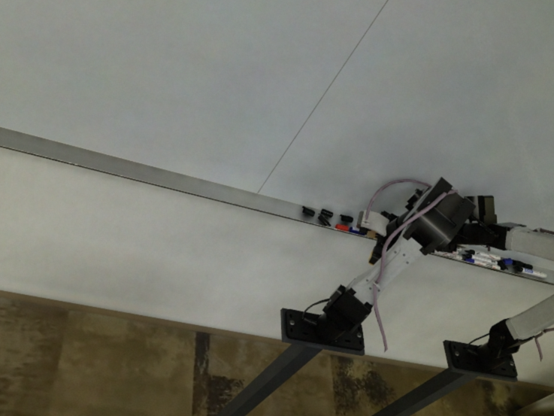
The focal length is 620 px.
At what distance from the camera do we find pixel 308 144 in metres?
1.469

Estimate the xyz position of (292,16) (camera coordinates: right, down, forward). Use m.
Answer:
(0.029, -0.366, 1.185)

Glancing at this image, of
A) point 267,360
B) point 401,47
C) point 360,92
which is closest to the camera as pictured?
point 401,47

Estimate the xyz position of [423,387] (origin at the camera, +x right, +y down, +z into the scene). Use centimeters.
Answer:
(41.6, 50.8, 176.2)

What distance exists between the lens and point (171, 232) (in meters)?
1.755

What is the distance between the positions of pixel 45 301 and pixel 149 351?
0.382m

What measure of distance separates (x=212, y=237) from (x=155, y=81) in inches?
23.42

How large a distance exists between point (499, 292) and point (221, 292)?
3.051 feet

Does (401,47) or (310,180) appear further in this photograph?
(310,180)

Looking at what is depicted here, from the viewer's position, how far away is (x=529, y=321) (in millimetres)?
1448

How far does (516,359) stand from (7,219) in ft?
6.553

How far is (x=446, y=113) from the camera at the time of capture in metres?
1.403

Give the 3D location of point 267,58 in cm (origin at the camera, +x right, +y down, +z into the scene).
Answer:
(-1.8, -30.4, 126.3)

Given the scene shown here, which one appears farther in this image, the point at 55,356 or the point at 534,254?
the point at 55,356

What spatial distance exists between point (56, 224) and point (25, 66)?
1.857 feet

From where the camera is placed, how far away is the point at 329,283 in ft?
6.585

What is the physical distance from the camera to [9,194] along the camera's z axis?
1598 mm

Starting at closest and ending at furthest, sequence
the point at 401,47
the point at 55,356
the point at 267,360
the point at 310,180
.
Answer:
1. the point at 401,47
2. the point at 310,180
3. the point at 55,356
4. the point at 267,360

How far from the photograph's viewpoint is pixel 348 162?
1.523 metres

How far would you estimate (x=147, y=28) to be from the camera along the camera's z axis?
1.197m

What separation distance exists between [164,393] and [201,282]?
0.409m

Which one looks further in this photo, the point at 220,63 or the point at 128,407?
the point at 128,407

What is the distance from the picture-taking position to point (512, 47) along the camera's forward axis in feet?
4.133
